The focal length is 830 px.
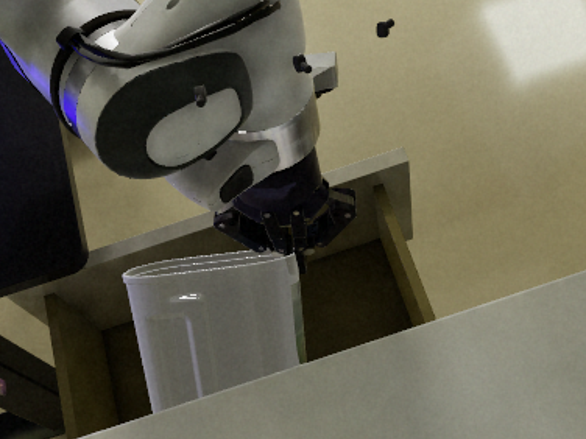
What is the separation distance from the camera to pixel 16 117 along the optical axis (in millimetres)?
860

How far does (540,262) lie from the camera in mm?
1471

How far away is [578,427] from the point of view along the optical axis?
547 millimetres

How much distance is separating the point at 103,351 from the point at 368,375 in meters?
0.524

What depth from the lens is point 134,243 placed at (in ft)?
2.899

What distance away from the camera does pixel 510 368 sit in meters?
0.570

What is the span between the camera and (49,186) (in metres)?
0.819

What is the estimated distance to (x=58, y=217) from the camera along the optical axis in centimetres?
80.3

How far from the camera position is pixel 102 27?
53.8cm

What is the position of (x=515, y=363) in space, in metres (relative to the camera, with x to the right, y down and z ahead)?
(0.153, 0.099, 0.571)

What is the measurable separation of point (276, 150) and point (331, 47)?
116.0 centimetres

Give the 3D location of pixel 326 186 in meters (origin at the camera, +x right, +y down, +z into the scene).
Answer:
(0.029, -0.029, 0.719)

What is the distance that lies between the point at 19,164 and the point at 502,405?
0.531 meters

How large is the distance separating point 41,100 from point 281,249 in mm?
312

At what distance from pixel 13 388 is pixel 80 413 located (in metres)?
0.419

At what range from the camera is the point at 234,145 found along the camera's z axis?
61.1 centimetres

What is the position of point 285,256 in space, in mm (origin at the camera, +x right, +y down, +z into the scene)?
(-7, 34, 772)
